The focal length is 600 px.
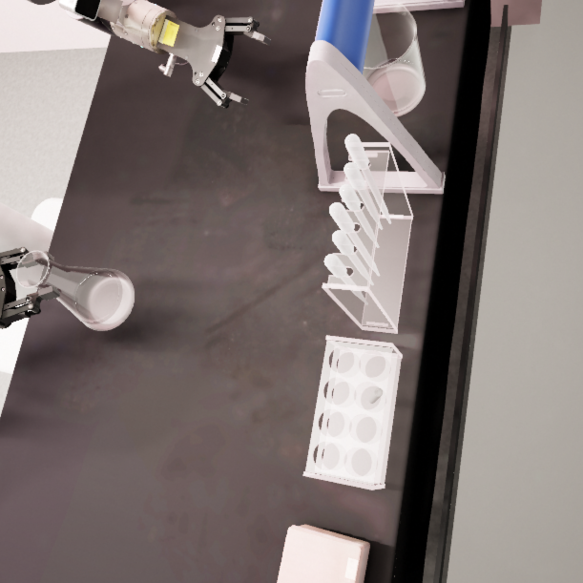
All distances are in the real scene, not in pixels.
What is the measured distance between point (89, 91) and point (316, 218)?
5.109ft

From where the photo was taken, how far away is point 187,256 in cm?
85.6

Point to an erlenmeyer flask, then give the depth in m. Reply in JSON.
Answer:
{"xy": [93, 293], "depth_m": 0.739}

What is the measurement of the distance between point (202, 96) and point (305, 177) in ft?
0.774

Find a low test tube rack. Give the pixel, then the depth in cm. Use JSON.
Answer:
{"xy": [364, 430], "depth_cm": 70.3}

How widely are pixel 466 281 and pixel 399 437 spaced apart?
0.845 m

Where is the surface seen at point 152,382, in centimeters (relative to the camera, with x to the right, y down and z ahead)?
(-19.1, 12.4, 81.9)

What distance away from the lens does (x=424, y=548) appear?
93.4 cm

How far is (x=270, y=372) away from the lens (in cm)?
76.8

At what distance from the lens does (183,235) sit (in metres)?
0.868

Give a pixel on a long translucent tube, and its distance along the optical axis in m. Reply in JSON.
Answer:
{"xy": [360, 161], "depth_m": 0.583}

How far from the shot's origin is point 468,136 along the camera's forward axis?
0.978 m

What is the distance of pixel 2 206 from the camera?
111.3 centimetres

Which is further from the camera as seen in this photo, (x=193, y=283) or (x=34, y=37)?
(x=34, y=37)

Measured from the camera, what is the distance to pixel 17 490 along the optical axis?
841 millimetres

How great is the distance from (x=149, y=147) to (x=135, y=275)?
0.210 metres

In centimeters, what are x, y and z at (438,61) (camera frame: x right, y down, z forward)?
(20.1, -31.5, 81.2)

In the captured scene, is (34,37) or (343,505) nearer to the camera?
(343,505)

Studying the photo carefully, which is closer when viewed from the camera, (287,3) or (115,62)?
(287,3)

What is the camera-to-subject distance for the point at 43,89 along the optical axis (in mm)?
2125
